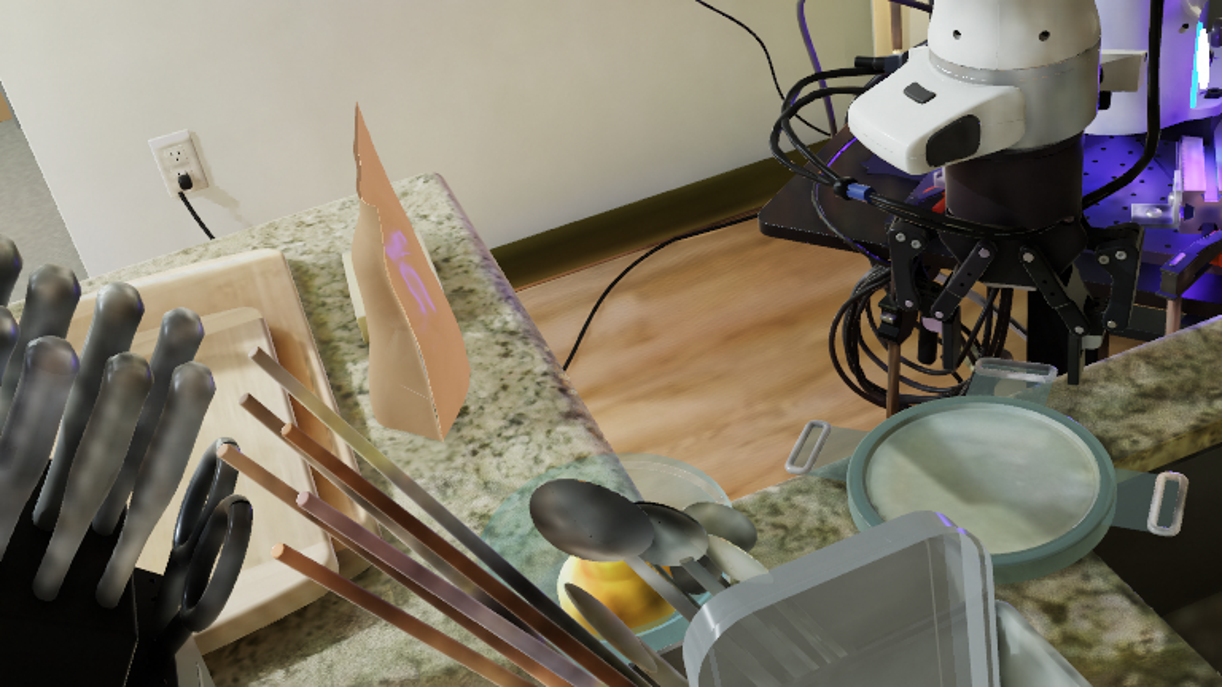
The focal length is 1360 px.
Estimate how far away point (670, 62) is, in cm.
260.1
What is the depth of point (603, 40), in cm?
253.2
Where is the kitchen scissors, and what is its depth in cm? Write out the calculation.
Pixel: (218, 530)
Edge pixels: (181, 648), (237, 442)
Span in pixels = √((237 − 181)² + (648 − 442)²) = 213 px
True span ≈ 9.8 cm
Depth = focal length × true span ÷ span in pixels = 1360 × 9.8 ÷ 213 = 62.6 cm
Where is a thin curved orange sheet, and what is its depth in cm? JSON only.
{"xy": [422, 333], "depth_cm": 89.0}
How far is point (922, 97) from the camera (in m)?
0.713
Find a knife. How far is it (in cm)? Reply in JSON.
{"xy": [21, 426], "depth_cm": 53.3}
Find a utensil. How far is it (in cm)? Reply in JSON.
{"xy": [594, 611], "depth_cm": 54.7}
